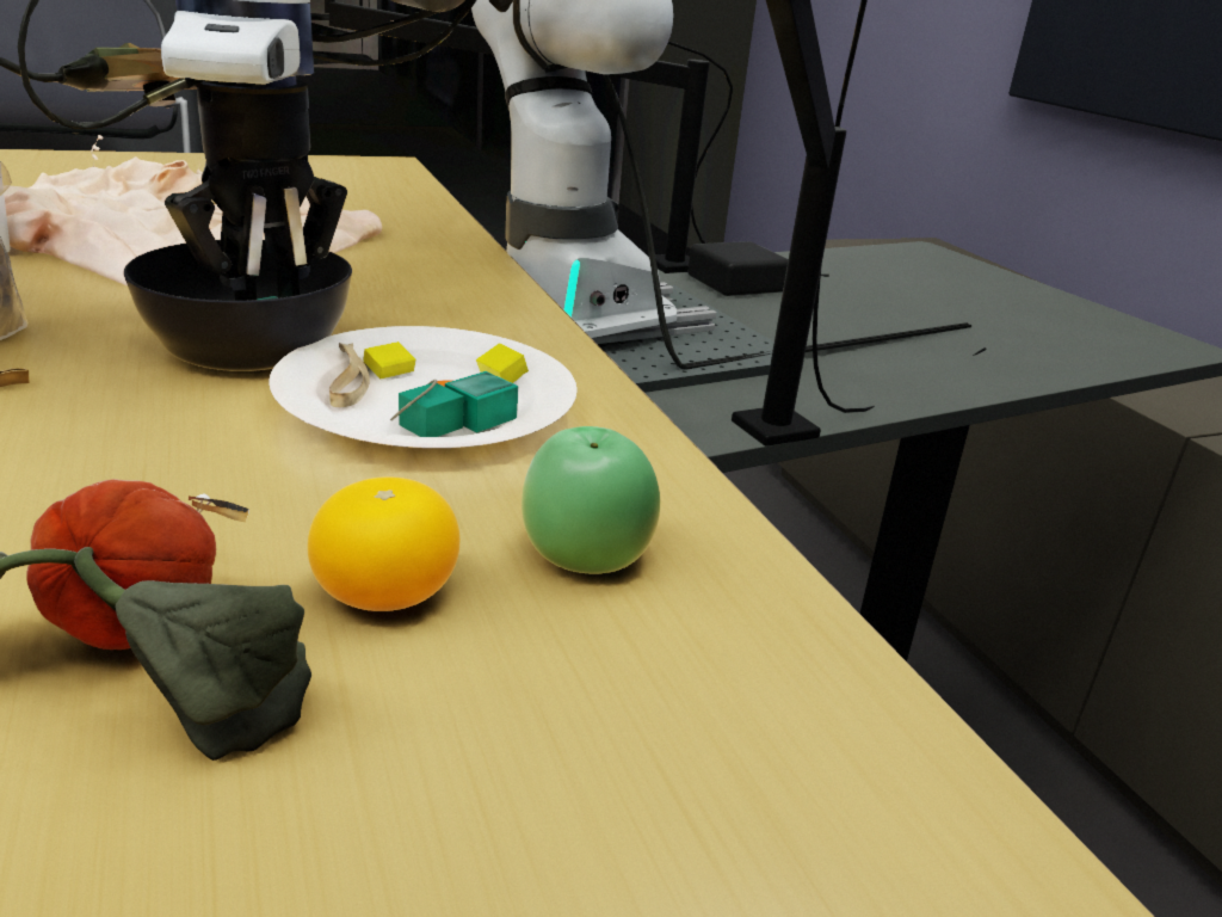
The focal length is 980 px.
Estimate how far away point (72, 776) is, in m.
0.396
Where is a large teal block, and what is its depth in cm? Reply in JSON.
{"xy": [491, 391], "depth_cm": 70.2}
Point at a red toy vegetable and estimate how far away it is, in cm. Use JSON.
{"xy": [158, 603], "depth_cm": 40.2}
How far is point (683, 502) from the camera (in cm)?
64.3
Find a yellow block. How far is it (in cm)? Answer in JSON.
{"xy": [388, 359], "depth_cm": 77.3}
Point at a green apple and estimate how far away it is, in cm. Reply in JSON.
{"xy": [580, 486], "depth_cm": 52.3}
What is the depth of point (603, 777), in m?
0.420
